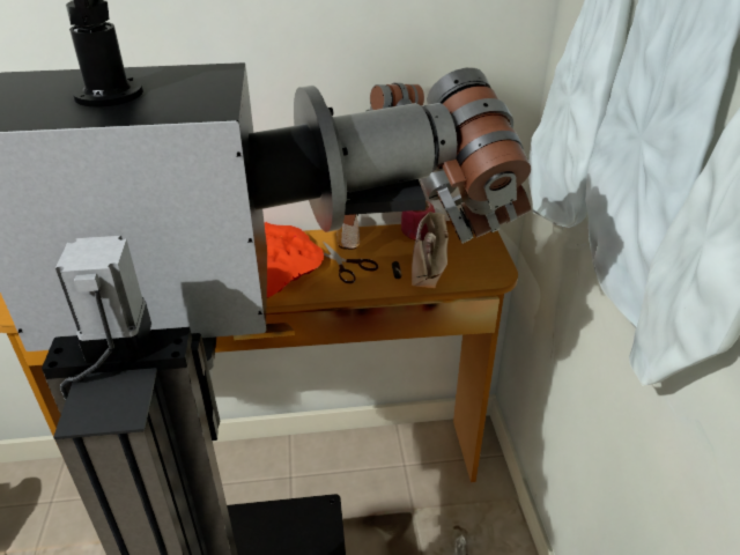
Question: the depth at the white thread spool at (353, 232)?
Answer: 1.47 m

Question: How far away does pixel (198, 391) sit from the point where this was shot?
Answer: 0.71 m

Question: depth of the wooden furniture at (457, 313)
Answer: 1.47 m

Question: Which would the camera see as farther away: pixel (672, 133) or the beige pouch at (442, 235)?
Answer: the beige pouch at (442, 235)

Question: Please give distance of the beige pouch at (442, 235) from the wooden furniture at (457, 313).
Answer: 0.18 m

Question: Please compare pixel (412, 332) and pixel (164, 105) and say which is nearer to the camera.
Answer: pixel (164, 105)

